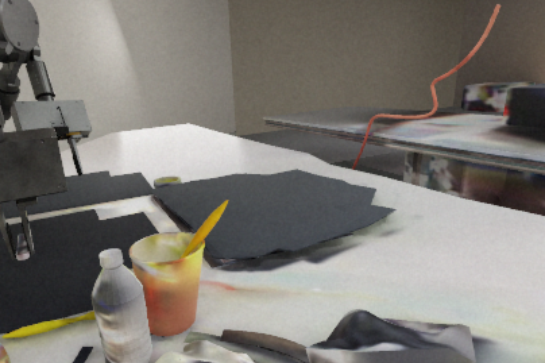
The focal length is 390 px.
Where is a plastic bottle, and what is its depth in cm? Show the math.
Location: (115, 327)
Edge pixels: (97, 324), (146, 315)
Span in the image = sqrt((146 - 97)^2 + (324 - 315)^2) = 50 px
Actual span: about 6.4 cm
Depth = focal length * actual span / span in the image = 390 * 6.4 / 50 = 49.9 cm
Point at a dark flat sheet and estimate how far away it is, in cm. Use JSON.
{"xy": [261, 201], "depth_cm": 111.7}
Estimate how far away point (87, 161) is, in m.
2.037
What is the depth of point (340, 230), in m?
0.887
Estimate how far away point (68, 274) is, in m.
0.826
